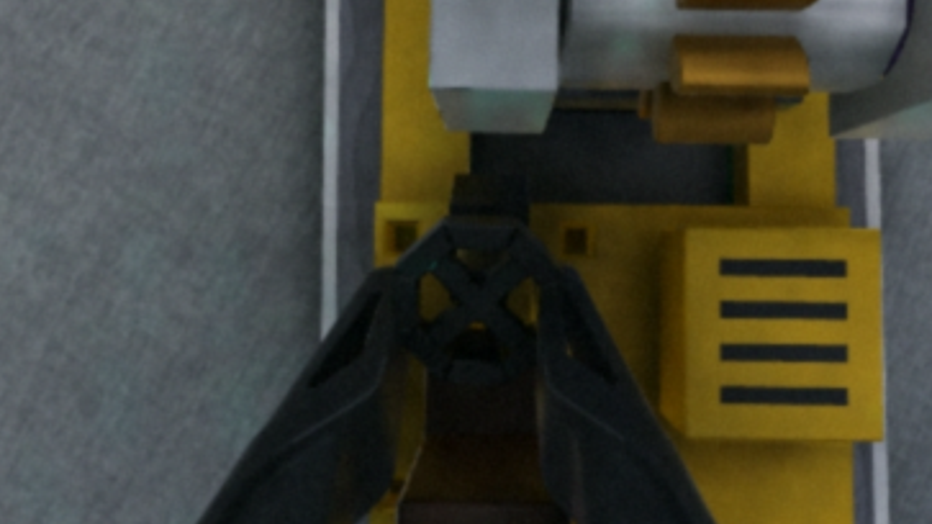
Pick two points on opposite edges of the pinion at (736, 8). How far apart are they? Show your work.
Real size ≈ 2.7 cm
Endpoints: (567, 8), (905, 8)
Size in the image = 905 - 567 = 338 px
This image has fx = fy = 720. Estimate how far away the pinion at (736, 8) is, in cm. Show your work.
Depth = focal length × real size / size in the image = 720 × 2.7 / 338 = 5.8 cm
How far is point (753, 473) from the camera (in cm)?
11.6
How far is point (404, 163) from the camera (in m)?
0.124
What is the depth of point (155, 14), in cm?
16.1
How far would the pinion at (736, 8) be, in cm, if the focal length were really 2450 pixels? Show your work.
Depth = focal length × real size / size in the image = 2450 × 2.7 / 338 = 19.6 cm
